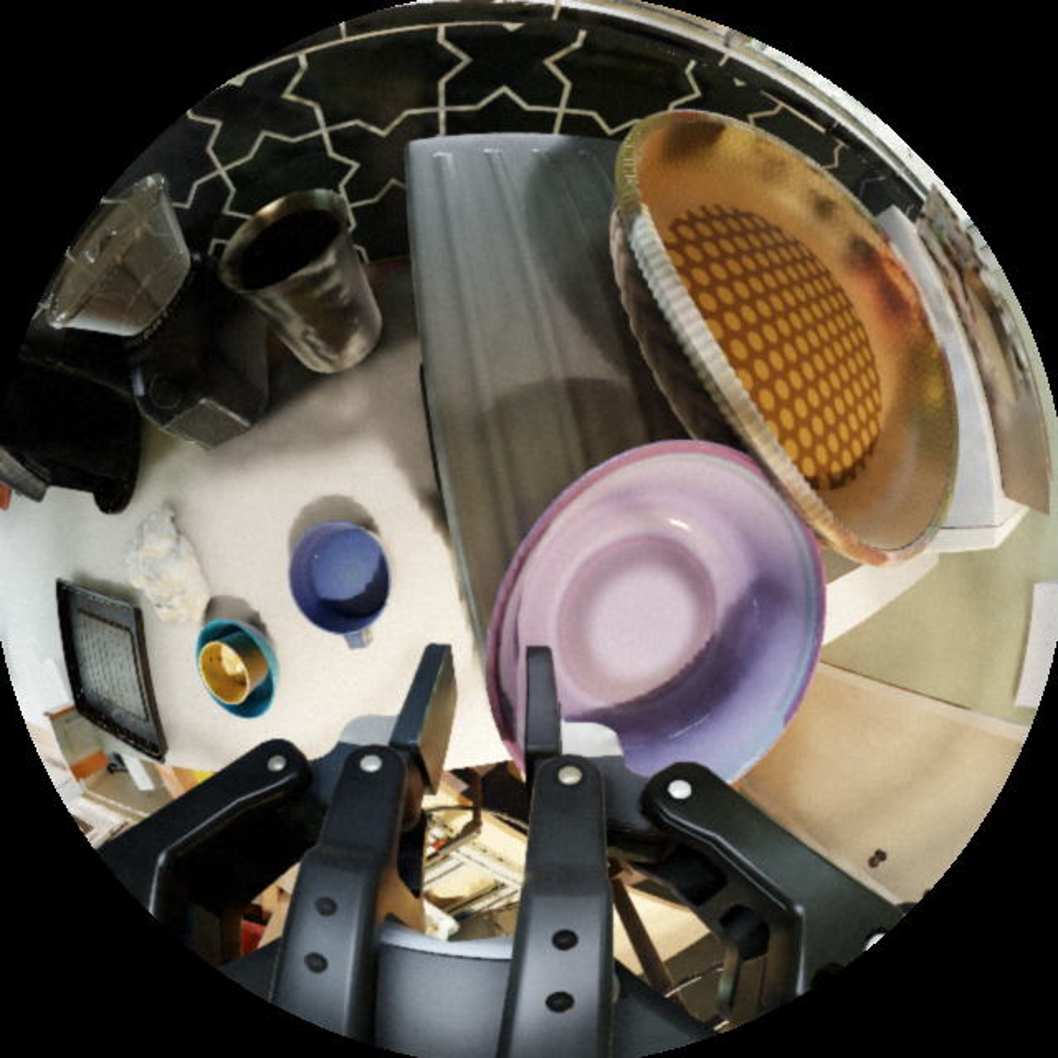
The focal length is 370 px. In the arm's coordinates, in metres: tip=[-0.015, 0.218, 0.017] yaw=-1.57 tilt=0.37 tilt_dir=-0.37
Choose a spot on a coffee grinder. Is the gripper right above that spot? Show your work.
Coffee grinder: at (171, 308)
Spot straight below the gripper: (488, 644)
Gap right in the image ≈ -0.300 m
Gap up in the image ≈ 0.241 m
Image right, in the arm's axes = (cos(yaw), sin(yaw)) = (cos(-1.57), sin(-1.57)) = (0.001, -1.000)
Image up, in the arm's axes = (-sin(yaw), cos(yaw)) = (1.000, 0.001)
Move = gap right * image right + gap up * image up = -0.300 * (0.001, -1.000) + 0.241 * (1.000, 0.001) = (0.241, 0.300) m
Goal = tip + move = (-0.015, 0.218) + (0.241, 0.300) = (0.226, 0.518) m
Length of the move = sqrt(0.241^2 + 0.300^2) = 0.385 m
Lined up (within 0.02 m)? 0.385 >= 0.02, so no
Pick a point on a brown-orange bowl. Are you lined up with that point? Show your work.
Brown-orange bowl: at (764, 339)
Spot straight below the gripper: (488, 644)
Gap right in the image ≈ 0.130 m
Gap up in the image ≈ 0.134 m
Image right, in the arm's axes = (cos(yaw), sin(yaw)) = (cos(-1.57), sin(-1.57)) = (0.001, -1.000)
Image up, in the arm's axes = (-sin(yaw), cos(yaw)) = (1.000, 0.001)
Move = gap right * image right + gap up * image up = 0.130 * (0.001, -1.000) + 0.134 * (1.000, 0.001) = (0.134, -0.130) m
Goal = tip + move = (-0.015, 0.218) + (0.134, -0.130) = (0.119, 0.088) m
Length of the move = sqrt(0.134^2 + (-0.130)^2) = 0.187 m
Lined up (within 0.02 m)? 0.187 >= 0.02, so no
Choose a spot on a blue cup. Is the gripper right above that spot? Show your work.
Blue cup: at (338, 572)
Spot straight below the gripper: (488, 644)
Gap right in the image ≈ -0.152 m
Gap up in the image ≈ -0.001 m
Image right, in the arm's axes = (cos(yaw), sin(yaw)) = (cos(-1.57), sin(-1.57)) = (0.001, -1.000)
Image up, in the arm's axes = (-sin(yaw), cos(yaw)) = (1.000, 0.001)
Move = gap right * image right + gap up * image up = -0.152 * (0.001, -1.000) + (-0.001) * (1.000, 0.001) = (-0.001, 0.152) m
Goal = tip + move = (-0.015, 0.218) + (-0.001, 0.152) = (-0.016, 0.370) m
Length of the move = sqrt((-0.001)^2 + 0.152^2) = 0.152 m
Lined up (within 0.02 m)? 0.152 >= 0.02, so no
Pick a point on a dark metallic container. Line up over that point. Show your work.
Dark metallic container: at (328, 303)
Spot straight below the gripper: (488, 644)
Gap right in the image ≈ -0.141 m
Gap up in the image ≈ 0.236 m
Image right, in the arm's axes = (cos(yaw), sin(yaw)) = (cos(-1.57), sin(-1.57)) = (0.001, -1.000)
Image up, in the arm's axes = (-sin(yaw), cos(yaw)) = (1.000, 0.001)
Move = gap right * image right + gap up * image up = -0.141 * (0.001, -1.000) + 0.236 * (1.000, 0.001) = (0.236, 0.141) m
Goal = tip + move = (-0.015, 0.218) + (0.236, 0.141) = (0.221, 0.359) m
Length of the move = sqrt(0.236^2 + 0.141^2) = 0.275 m
Lined up to begin with (within 0.02 m)? 0.275 >= 0.02, so no
